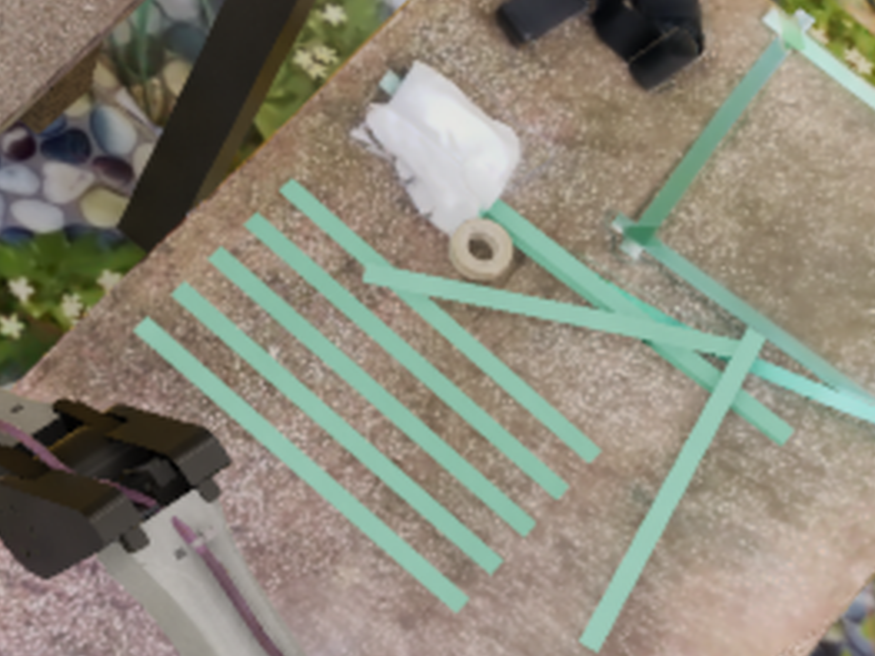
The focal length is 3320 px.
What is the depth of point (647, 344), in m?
2.414
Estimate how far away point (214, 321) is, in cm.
228.8
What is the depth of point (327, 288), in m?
2.332
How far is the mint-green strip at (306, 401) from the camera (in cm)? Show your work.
Real size: about 29.1 cm
Endpoints: (176, 287), (495, 566)
Apparent size = sqrt((495 - 176)^2 + (566 - 287)^2) = 424 px
Depth = focal length * real size / apparent size = 3320 * 29.1 / 424 = 227.9 cm
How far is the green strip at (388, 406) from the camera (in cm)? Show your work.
Real size: about 29.1 cm
Endpoints: (214, 253), (529, 529)
Apparent size = sqrt((529 - 214)^2 + (529 - 253)^2) = 419 px
Depth = focal length * real size / apparent size = 3320 * 29.1 / 419 = 230.6 cm
